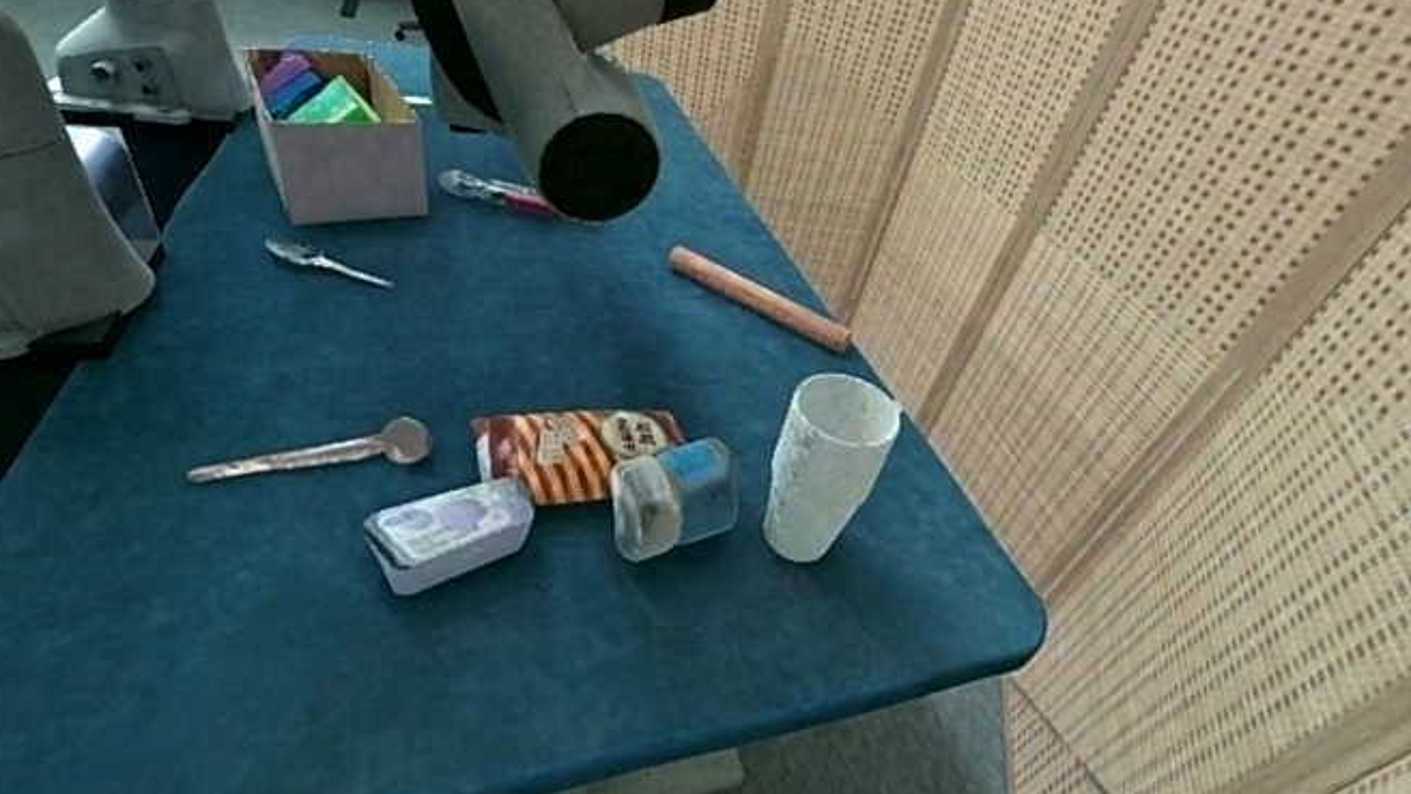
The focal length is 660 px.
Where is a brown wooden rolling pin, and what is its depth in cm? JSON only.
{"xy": [706, 270], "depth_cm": 80.3}
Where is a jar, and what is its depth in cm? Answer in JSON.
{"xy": [715, 485], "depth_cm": 47.0}
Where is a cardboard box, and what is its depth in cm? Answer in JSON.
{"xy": [366, 183], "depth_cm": 76.2}
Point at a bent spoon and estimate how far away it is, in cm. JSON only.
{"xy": [398, 444], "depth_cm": 52.8}
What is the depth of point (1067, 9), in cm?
117.7
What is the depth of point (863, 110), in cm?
168.7
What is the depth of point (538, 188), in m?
0.366
